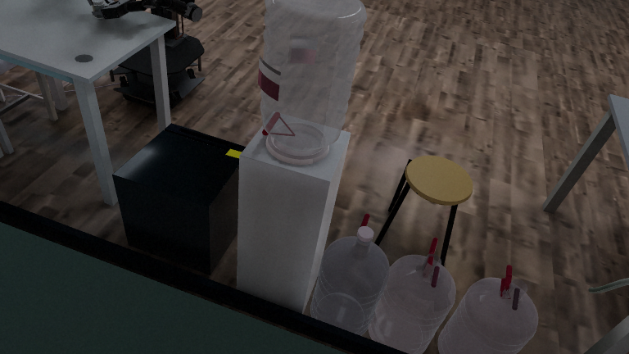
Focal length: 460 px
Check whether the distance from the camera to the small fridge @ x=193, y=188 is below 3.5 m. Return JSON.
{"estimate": true}
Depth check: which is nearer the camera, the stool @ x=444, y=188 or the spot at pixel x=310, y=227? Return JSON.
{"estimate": "spot at pixel x=310, y=227"}
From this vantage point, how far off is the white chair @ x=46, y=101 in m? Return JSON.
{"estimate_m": 2.61}
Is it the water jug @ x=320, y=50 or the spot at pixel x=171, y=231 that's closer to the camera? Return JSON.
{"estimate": "water jug @ x=320, y=50"}
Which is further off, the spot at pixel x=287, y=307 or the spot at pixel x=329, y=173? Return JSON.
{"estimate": "spot at pixel x=287, y=307"}
